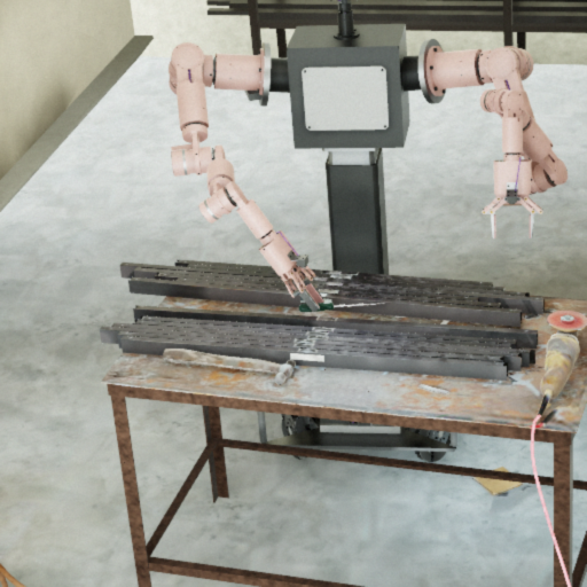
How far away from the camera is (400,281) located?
410.2 centimetres

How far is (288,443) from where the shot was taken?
4.579 m

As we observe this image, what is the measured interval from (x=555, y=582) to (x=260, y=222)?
1076 mm

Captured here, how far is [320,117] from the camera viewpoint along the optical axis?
4.311 metres

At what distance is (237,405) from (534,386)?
2.197ft

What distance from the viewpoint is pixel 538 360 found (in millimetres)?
3784

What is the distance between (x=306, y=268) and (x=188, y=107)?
21.25 inches

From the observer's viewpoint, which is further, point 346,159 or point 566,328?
point 346,159

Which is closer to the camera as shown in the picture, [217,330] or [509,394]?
[509,394]

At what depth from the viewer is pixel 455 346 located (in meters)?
3.792

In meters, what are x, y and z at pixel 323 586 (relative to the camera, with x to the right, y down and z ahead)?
(0.072, 0.698, 3.944)

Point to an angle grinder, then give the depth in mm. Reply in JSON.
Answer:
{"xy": [553, 380], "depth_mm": 3600}

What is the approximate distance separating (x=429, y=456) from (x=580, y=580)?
2.735 ft

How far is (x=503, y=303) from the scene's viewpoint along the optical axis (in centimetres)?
398.6

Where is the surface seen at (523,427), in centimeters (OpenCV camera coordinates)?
(49.2, 28.6, 354.3)

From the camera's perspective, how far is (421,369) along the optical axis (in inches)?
148.02

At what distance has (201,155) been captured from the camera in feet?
13.566

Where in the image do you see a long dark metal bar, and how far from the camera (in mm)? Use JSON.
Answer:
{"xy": [508, 300], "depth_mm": 3979}

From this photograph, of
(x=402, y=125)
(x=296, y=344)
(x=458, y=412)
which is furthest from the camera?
(x=402, y=125)

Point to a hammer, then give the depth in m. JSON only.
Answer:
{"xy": [186, 357], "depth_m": 3.871}
